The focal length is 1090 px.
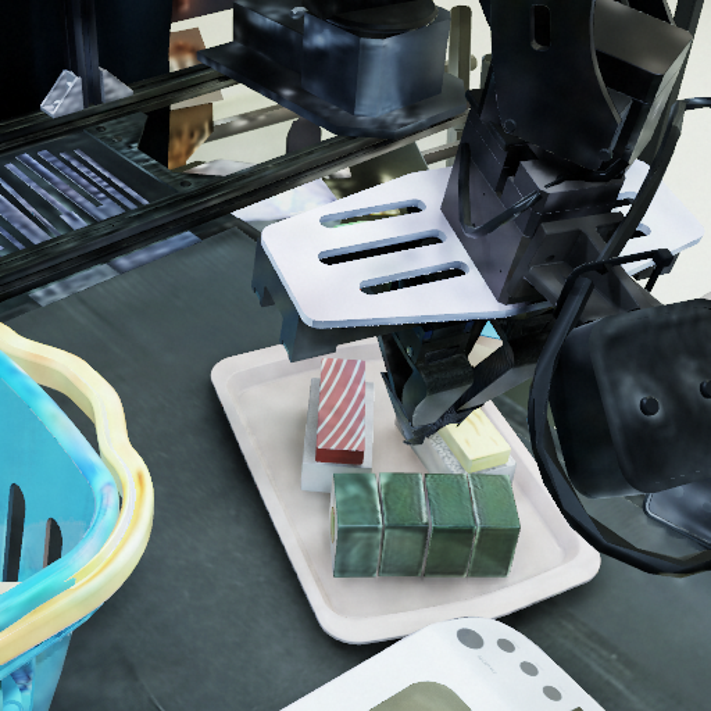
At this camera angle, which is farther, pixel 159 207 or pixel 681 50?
pixel 159 207

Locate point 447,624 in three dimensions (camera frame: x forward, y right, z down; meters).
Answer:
(0.481, 0.041, 0.119)

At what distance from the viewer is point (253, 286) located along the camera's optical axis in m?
0.354

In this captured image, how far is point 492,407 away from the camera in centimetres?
63.0

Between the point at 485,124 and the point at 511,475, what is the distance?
0.298 m

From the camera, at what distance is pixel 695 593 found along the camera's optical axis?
546 millimetres

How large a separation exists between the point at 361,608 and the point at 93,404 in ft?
0.560

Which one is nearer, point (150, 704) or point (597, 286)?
point (597, 286)

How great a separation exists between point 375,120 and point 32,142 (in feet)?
0.896

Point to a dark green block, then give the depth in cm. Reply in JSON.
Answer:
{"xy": [346, 545], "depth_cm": 51.8}

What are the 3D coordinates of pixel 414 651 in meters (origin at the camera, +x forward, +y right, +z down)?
(0.465, 0.025, 0.127)

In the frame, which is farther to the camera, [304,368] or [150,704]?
[304,368]

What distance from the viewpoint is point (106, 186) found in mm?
821

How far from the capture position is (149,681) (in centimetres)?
48.3

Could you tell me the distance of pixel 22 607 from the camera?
352 millimetres

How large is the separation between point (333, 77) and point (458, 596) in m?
0.499

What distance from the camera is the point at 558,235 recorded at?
12.04 inches

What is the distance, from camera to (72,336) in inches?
26.51
